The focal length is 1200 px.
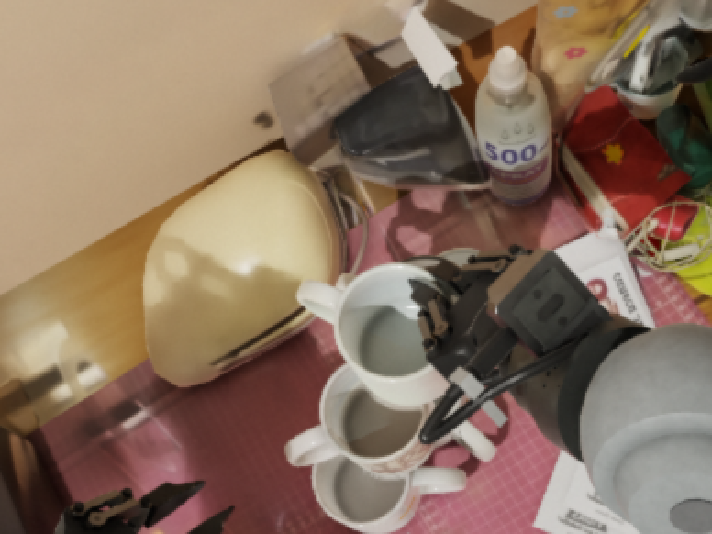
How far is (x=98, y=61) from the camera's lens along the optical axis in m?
0.99

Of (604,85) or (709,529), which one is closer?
(709,529)

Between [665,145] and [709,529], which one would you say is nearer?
[709,529]

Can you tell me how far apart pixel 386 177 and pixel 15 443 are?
0.43 m

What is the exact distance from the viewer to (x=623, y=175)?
1.09 meters

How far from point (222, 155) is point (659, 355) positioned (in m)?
0.71

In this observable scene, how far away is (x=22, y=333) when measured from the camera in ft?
3.88

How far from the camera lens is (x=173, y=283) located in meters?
1.09

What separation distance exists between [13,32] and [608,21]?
46.6 centimetres

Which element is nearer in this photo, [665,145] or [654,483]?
[654,483]

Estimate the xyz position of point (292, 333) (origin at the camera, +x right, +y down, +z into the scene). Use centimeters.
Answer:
(-5.9, 6.2, 111.6)

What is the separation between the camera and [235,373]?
3.720 feet

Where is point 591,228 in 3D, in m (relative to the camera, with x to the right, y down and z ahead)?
(0.213, -0.035, 1.104)

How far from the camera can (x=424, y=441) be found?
0.59m

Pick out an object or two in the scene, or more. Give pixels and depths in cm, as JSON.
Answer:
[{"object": "red pouch", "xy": [600, 166], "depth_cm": 110.8}, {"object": "translucent spray bottle", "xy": [511, 153], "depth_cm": 101.4}]

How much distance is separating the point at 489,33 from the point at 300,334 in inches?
13.75

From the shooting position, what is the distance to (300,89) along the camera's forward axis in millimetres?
1092

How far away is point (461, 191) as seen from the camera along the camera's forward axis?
1.15m
